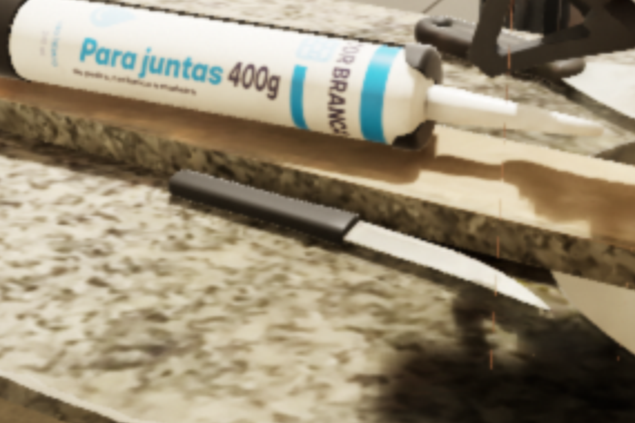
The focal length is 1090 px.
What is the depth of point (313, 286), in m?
0.47
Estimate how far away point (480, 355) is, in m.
0.43
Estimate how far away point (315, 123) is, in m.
0.53
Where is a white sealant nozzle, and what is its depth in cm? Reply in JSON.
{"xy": [515, 112], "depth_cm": 50.9}
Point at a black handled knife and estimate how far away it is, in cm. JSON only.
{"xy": [477, 272], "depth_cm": 47.2}
